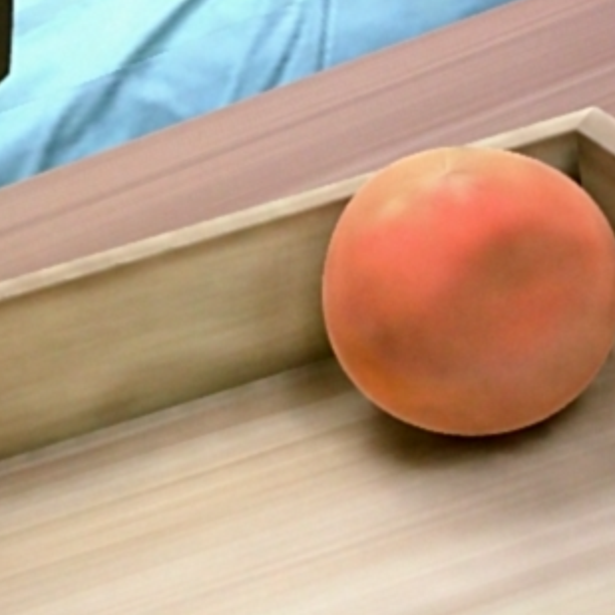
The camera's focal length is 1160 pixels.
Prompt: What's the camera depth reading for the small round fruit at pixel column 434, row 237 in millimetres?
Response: 185

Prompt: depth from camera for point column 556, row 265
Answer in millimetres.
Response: 182

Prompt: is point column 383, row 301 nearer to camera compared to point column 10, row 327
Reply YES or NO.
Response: YES

